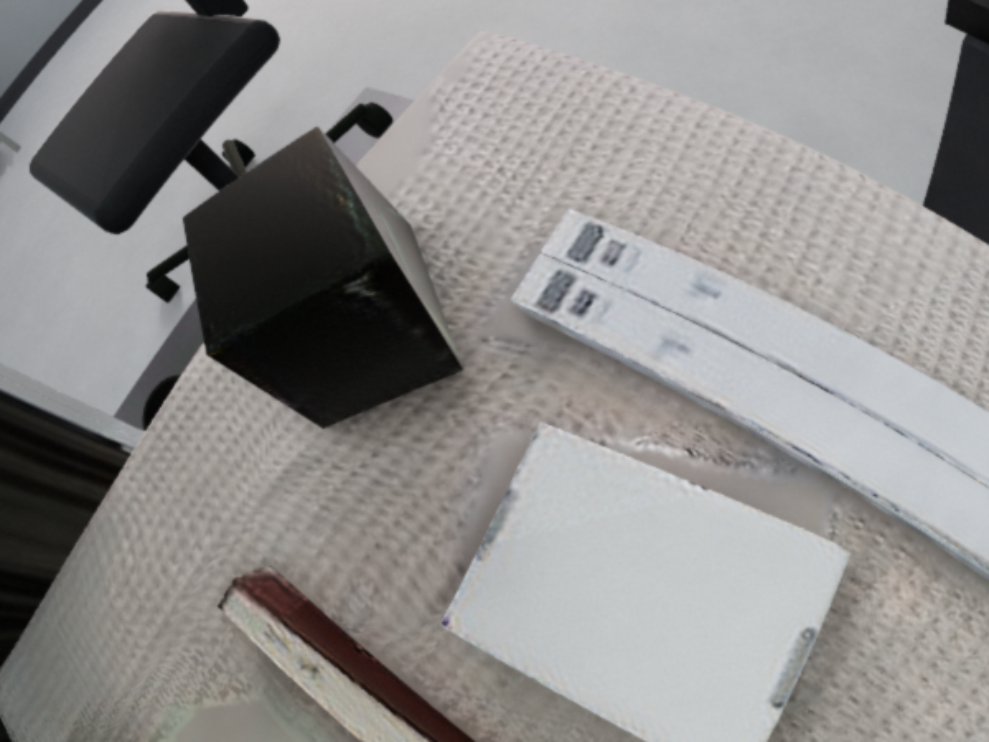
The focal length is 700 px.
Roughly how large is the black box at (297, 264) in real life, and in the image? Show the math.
Actual span ≈ 13.7 cm
Endpoints: (256, 165), (360, 413)
Apparent span = √((360 - 256)² + (413 - 165)²) = 269 px
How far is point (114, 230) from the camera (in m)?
1.01
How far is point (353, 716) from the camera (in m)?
0.30
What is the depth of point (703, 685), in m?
0.22
